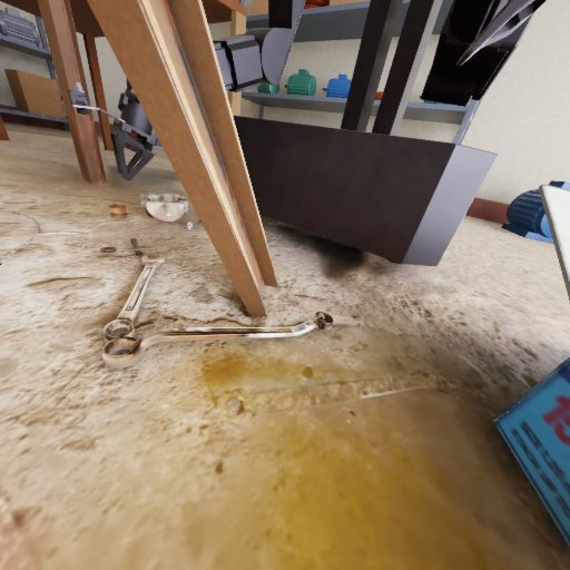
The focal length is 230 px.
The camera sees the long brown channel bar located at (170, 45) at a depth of 14 cm.
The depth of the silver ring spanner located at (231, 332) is 26 cm.
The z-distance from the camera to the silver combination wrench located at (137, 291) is 30 cm.
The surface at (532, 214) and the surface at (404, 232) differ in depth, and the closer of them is the surface at (404, 232).
